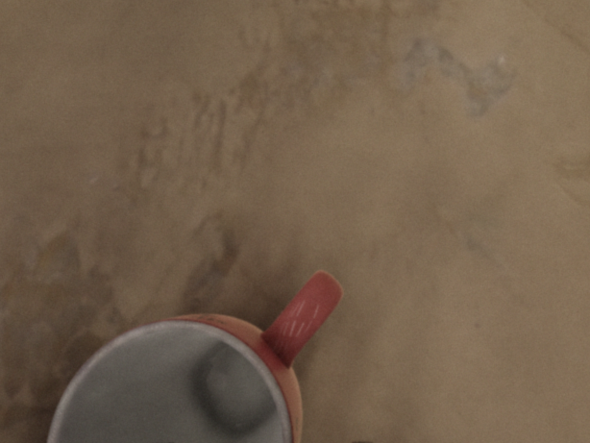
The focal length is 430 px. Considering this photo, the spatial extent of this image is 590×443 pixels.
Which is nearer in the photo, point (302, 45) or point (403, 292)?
point (403, 292)

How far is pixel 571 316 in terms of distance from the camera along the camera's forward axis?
0.651ft

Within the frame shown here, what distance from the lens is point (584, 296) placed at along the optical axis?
19.9 centimetres

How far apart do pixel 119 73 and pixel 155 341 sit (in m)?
0.16

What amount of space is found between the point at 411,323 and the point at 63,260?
0.586 ft

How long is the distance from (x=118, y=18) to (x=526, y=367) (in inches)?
11.06

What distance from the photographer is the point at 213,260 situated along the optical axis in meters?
0.22

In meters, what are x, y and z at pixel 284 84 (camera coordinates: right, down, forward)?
(-0.005, -0.074, 0.232)

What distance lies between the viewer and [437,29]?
0.23m

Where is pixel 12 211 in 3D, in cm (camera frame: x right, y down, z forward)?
(-14.9, -0.5, 23.8)

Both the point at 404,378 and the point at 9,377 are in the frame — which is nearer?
the point at 404,378

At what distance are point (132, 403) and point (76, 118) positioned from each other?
157 mm

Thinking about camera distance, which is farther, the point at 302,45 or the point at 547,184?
the point at 302,45

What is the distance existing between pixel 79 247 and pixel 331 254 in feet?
0.43

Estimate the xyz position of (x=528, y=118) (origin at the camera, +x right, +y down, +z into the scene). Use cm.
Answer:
(11.9, -5.2, 21.4)

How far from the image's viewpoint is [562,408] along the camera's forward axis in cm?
19.3

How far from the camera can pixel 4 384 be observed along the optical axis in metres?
0.23

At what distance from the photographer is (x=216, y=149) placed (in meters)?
0.23

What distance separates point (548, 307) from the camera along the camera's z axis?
20.0 centimetres

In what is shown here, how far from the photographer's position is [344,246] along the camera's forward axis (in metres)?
0.21

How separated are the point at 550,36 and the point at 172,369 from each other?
24.7cm
